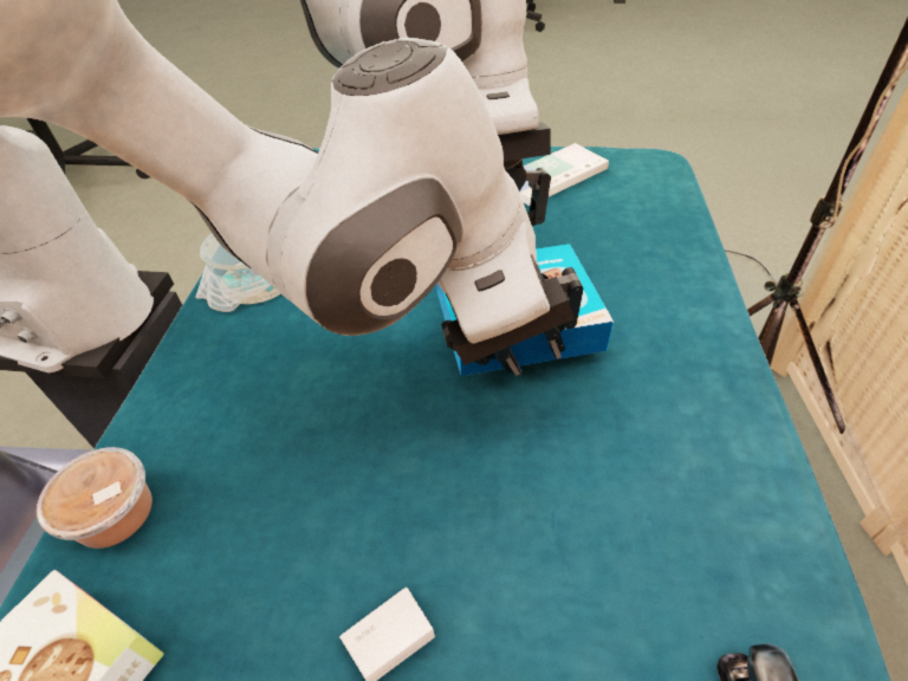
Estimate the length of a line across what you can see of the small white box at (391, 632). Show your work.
Actual span ≈ 6.0 cm
Opposite edges: (354, 660), (421, 611)
Span in pixels = √((421 - 354)² + (660 - 611)²) = 83 px
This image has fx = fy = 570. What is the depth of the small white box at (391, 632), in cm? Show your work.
Depth = focal length · actual span / span in pixels = 570 · 6.0 / 83 = 41.2 cm
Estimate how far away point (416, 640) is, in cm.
43.6
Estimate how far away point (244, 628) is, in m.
0.468
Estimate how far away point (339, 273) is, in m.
0.322
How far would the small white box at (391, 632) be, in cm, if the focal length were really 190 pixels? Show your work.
Depth = focal length · actual span / span in pixels = 190 · 6.0 / 83 = 13.7 cm
